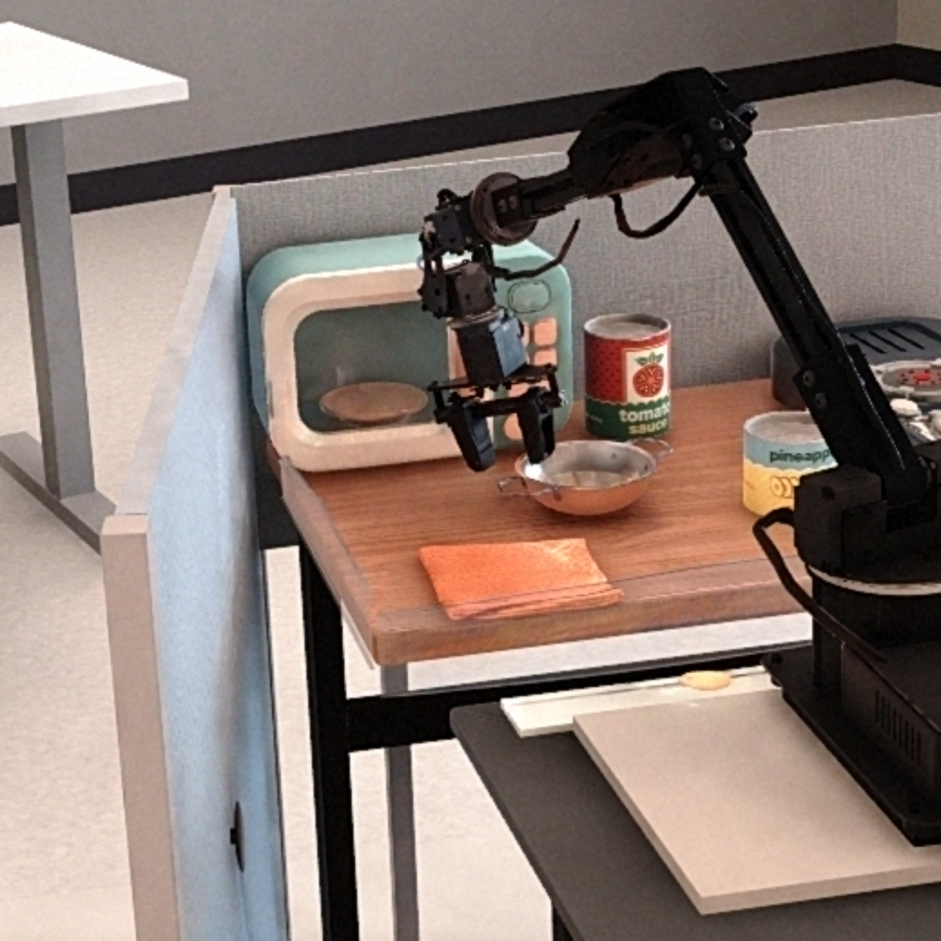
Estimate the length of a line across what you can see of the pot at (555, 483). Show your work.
True span ≈ 9.8 cm
Edge pixels: (506, 479), (650, 475)
Span in the image = sqrt((650 - 506)^2 + (479 - 475)^2) = 144 px
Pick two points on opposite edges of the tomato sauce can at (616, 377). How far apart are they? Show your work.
True span ≈ 6.4 cm
Edge pixels: (583, 377), (670, 377)
Span in the image = 670 - 583 = 87 px
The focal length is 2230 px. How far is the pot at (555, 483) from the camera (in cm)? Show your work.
Distance = focal length * true span / span in the image = 2230 * 9.8 / 144 = 151.8 cm
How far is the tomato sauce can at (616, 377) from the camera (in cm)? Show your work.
Distance = focal length * true span / span in the image = 2230 * 6.4 / 87 = 164.0 cm
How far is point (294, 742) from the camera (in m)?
2.749
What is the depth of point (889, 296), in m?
1.807
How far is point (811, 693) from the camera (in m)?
1.211
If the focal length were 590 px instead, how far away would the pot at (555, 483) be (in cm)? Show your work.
Distance = focal length * true span / span in the image = 590 * 9.8 / 144 = 40.2 cm
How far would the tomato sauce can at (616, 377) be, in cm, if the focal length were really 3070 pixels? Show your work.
Distance = focal length * true span / span in the image = 3070 * 6.4 / 87 = 225.8 cm
